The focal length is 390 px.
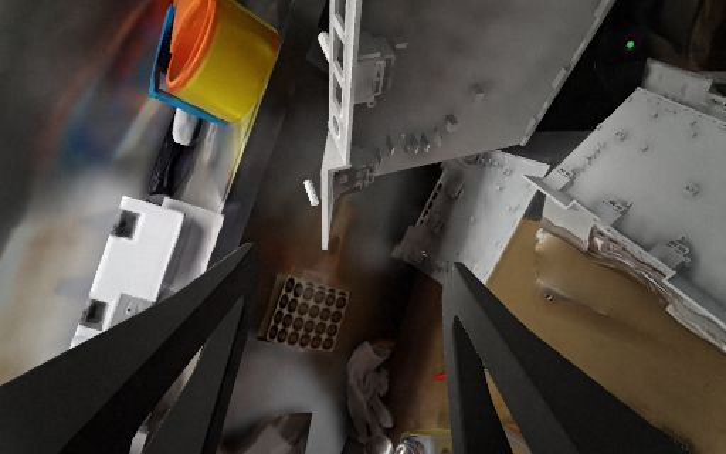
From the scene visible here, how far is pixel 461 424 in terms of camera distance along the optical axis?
0.303ft

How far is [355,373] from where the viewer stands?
2.057 feet

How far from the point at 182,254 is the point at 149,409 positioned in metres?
0.245

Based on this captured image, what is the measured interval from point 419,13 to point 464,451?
148 mm

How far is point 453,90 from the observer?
0.636 ft

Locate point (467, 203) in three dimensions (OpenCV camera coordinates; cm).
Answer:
(16.6, -3.7, 62.2)

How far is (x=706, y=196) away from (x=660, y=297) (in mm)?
109

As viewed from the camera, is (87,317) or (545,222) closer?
(87,317)

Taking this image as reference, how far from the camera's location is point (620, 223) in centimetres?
38.1

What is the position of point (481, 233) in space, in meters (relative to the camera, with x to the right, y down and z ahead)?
(0.179, 0.010, 0.590)

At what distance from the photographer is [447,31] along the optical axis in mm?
164

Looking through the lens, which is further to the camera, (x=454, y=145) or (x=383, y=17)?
(x=454, y=145)

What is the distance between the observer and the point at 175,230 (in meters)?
0.270

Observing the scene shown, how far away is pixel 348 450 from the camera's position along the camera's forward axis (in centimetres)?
63.1

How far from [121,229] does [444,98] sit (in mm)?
240

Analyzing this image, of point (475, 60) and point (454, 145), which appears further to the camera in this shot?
point (454, 145)

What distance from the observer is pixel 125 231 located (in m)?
0.281

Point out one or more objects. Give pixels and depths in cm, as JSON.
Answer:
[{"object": "yellow orange tape dispenser", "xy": [213, 77], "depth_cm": 28.9}, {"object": "grey work glove", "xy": [370, 406], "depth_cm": 62.4}, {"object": "white plastic housing", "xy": [677, 88], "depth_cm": 38.7}]
